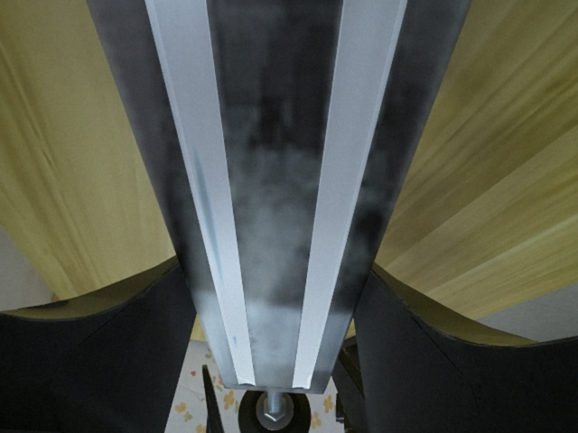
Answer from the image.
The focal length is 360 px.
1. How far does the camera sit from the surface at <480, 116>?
~0.210m
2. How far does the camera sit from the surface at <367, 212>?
~0.087m
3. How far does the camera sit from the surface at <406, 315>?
~0.084m
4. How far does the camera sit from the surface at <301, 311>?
~0.129m
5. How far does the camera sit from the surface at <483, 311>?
~0.471m
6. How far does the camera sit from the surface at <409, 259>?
~0.367m
